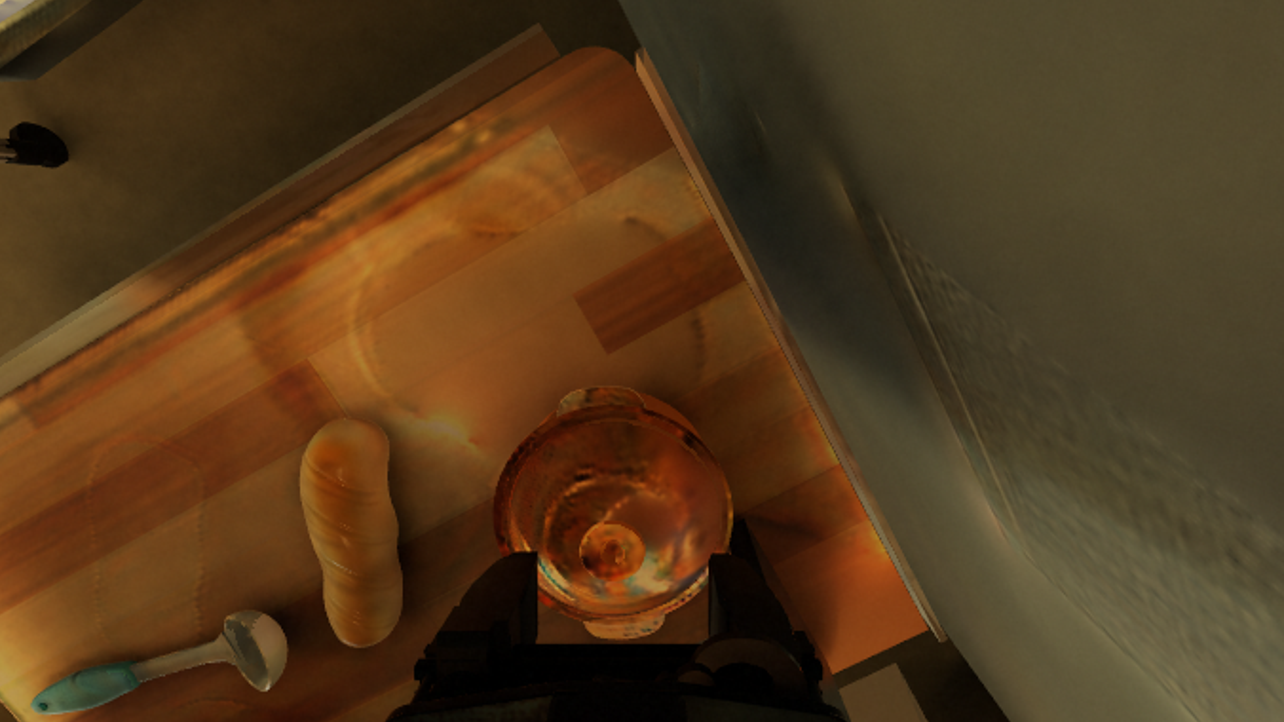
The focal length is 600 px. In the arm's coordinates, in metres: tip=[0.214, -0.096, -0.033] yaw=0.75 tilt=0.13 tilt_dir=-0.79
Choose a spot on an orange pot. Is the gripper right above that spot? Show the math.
Orange pot: at (589, 396)
Spot straight below the gripper: (626, 572)
Error right in the picture ≈ -0.013 m
Error up in the picture ≈ 0.053 m
Picture right, in the arm's axes = (cos(yaw), sin(yaw)) = (cos(0.75), sin(0.75)) = (0.732, 0.682)
Picture up, in the arm's axes = (-sin(yaw), cos(yaw)) = (-0.682, 0.732)
Move = error right * picture right + error up * picture up = -0.013 * (0.732, 0.682) + 0.053 * (-0.682, 0.732) = (-0.046, 0.030) m
New position = tip + move = (0.214, -0.096) + (-0.046, 0.030) = (0.168, -0.066) m
Distance to move = sqrt((-0.046)^2 + 0.030^2) = 0.055 m
Lined up (within 0.02 m)? 0.055 >= 0.02, so no
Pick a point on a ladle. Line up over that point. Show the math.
Ladle: at (240, 641)
Spot straight below the gripper: (626, 572)
Error right in the picture ≈ -0.175 m
Error up in the picture ≈ -0.071 m
Picture right, in the arm's axes = (cos(yaw), sin(yaw)) = (cos(0.75), sin(0.75)) = (0.732, 0.682)
Picture up, in the arm's axes = (-sin(yaw), cos(yaw)) = (-0.682, 0.732)
Move = error right * picture right + error up * picture up = -0.175 * (0.732, 0.682) + (-0.071) * (-0.682, 0.732) = (-0.080, -0.171) m
New position = tip + move = (0.214, -0.096) + (-0.080, -0.171) = (0.134, -0.267) m
Distance to move = sqrt((-0.080)^2 + (-0.171)^2) = 0.189 m
Lined up to begin with (within 0.02 m)? 0.189 >= 0.02, so no
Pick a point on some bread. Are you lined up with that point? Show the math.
Bread: at (344, 523)
Spot straight below the gripper: (626, 572)
Error right in the picture ≈ -0.112 m
Error up in the picture ≈ -0.001 m
Picture right, in the arm's axes = (cos(yaw), sin(yaw)) = (cos(0.75), sin(0.75)) = (0.732, 0.682)
Picture up, in the arm's axes = (-sin(yaw), cos(yaw)) = (-0.682, 0.732)
Move = error right * picture right + error up * picture up = -0.112 * (0.732, 0.682) + (-0.001) * (-0.682, 0.732) = (-0.081, -0.077) m
New position = tip + move = (0.214, -0.096) + (-0.081, -0.077) = (0.133, -0.173) m
Distance to move = sqrt((-0.081)^2 + (-0.077)^2) = 0.112 m
Lined up (within 0.02 m)? 0.112 >= 0.02, so no
